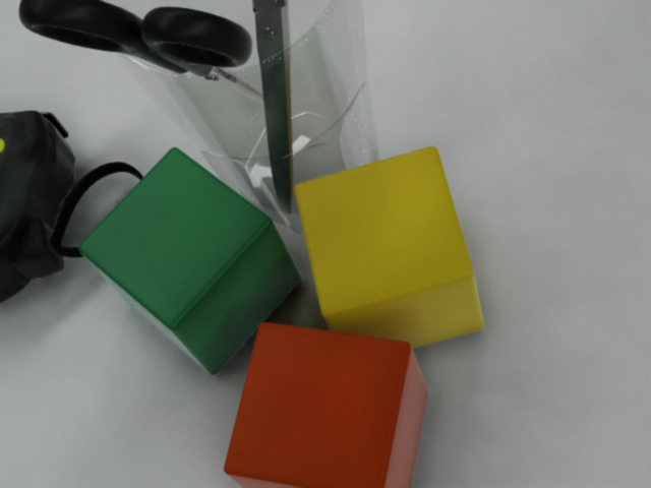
Is the green cube at x=178, y=280 more than 1 inch in width? Yes or no?
Yes.
Tell me which of the black handled utensil at x=198, y=52 and the green cube at x=178, y=280 sits nearer to the lens.
black handled utensil
